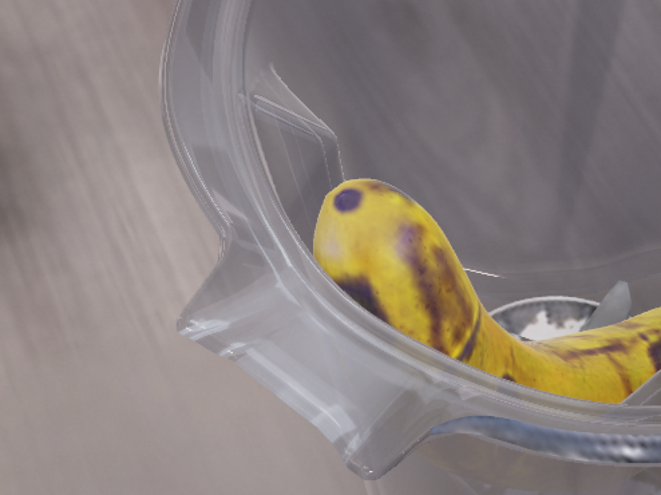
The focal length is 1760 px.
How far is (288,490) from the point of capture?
511mm

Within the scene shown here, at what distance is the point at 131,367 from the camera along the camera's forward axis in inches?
20.99

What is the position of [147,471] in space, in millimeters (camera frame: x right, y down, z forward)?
(-54, 66, 515)

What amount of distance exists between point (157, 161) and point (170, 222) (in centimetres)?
2.4

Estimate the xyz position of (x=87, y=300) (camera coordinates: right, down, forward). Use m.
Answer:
(-0.076, 0.016, 0.546)

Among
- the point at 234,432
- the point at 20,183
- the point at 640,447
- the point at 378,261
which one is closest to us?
the point at 640,447

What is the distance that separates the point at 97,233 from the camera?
55.8 centimetres

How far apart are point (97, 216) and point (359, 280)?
220 millimetres

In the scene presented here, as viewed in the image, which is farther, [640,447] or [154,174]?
[154,174]

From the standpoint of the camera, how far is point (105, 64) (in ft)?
1.95

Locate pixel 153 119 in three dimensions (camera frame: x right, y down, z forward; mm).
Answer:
(-59, -42, 580)

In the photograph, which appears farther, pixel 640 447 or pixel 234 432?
pixel 234 432

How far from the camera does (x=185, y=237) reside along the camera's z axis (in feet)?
1.82

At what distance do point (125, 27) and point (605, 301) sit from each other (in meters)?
0.20

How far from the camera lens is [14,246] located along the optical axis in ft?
1.83

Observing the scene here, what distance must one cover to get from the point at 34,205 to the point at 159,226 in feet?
0.14

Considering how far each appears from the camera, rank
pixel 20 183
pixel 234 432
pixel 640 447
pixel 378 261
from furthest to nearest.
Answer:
pixel 20 183
pixel 234 432
pixel 378 261
pixel 640 447

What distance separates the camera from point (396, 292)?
356 mm

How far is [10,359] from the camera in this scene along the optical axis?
53.6 cm

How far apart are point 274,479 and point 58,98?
15.8cm

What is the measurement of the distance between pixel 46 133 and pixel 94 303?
6.8 centimetres

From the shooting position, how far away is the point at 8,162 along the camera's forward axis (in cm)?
57.4

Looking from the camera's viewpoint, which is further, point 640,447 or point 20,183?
point 20,183
